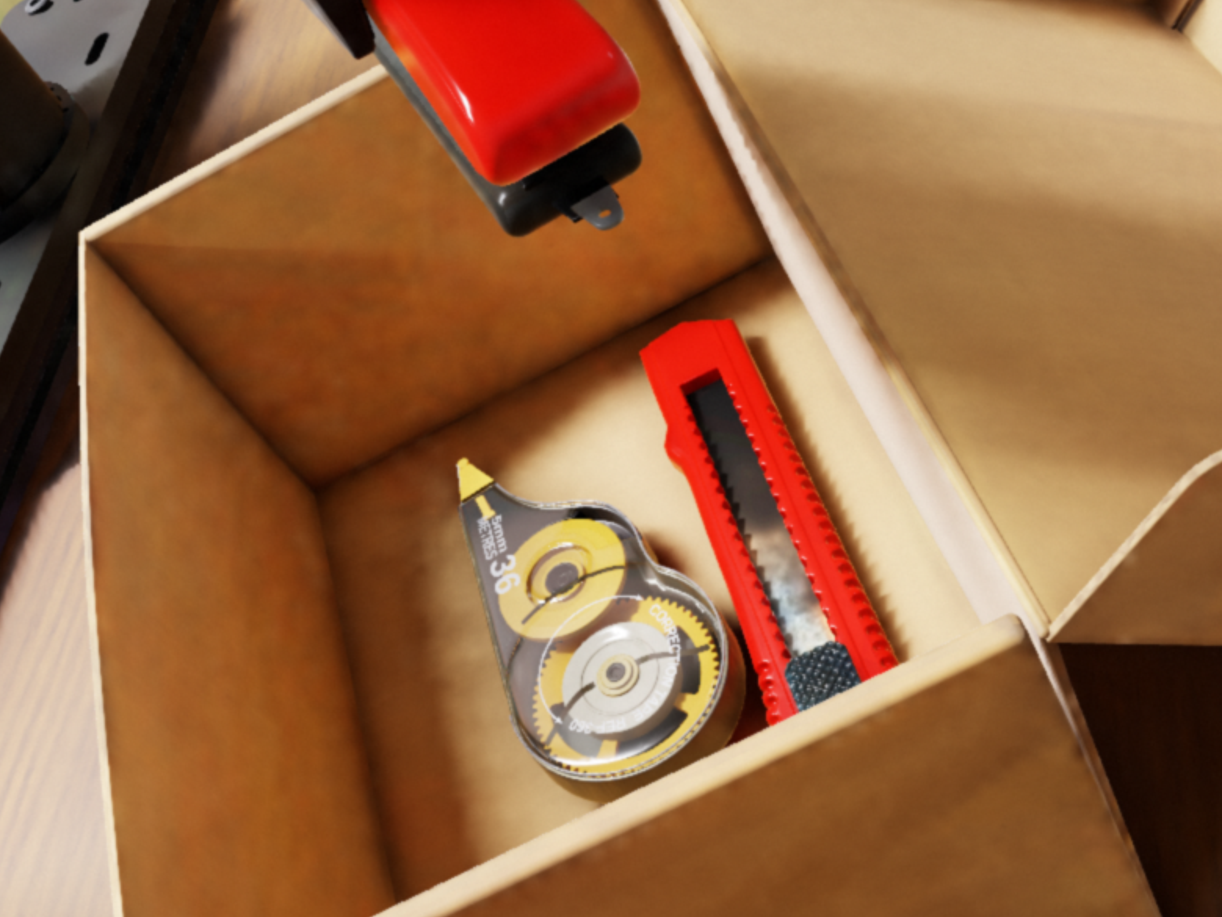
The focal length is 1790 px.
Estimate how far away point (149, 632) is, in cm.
31.8
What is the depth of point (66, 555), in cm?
47.2
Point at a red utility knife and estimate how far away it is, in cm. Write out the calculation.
Location: (821, 624)
Edge pixels: (706, 534), (813, 483)
Apparent span = sqrt((813 - 706)^2 + (534 - 483)^2) = 119 px
Real span ≈ 2.4 cm
Distance = focal length * real span / apparent span = 1790 * 2.4 / 119 = 36.1 cm
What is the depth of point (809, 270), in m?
0.335
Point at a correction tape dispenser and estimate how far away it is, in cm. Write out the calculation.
Location: (600, 634)
Edge pixels: (491, 642), (703, 589)
Apparent span = sqrt((703 - 491)^2 + (642 - 589)^2) = 219 px
Real span ≈ 4.7 cm
Distance = focal length * real span / apparent span = 1790 * 4.7 / 219 = 38.4 cm
